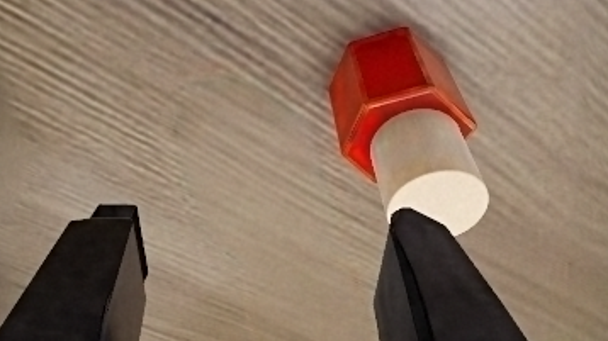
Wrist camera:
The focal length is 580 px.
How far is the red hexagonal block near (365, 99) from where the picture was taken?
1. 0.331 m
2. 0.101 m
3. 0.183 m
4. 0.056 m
3
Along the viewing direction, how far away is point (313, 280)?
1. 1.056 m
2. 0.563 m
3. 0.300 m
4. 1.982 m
3
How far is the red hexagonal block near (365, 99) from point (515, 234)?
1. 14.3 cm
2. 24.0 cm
1
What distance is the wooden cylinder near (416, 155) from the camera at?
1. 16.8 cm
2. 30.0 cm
1
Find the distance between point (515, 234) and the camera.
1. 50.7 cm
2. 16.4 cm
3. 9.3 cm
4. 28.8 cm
4
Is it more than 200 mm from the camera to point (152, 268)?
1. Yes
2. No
1
